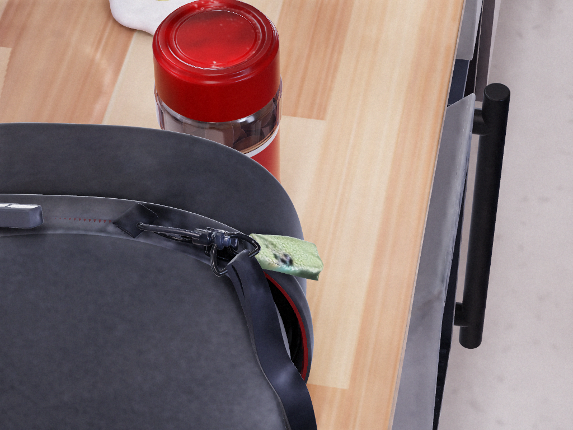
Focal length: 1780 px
The surface at (411, 195) vs the surface at (234, 95): is the first one nearer the camera? (Y/N)
=> N
The surface at (118, 391) vs the surface at (462, 323): is the first one nearer the camera? (Y/N)
=> Y
Please tell me the depth of the surface at (178, 407) as seen from the camera. I need it in cm. No need to be exact.
=> 54cm
Report the depth value at the surface at (87, 135). I need it in cm. No need to be exact.
=> 56cm
How far away does the surface at (15, 403) sit from the point where this was shot, in cm? No need to be exact.
=> 55cm
Kindly provide the distance between the surface at (411, 195) and the surface at (462, 323). I need it in cm. No need to be exact.
=> 36cm
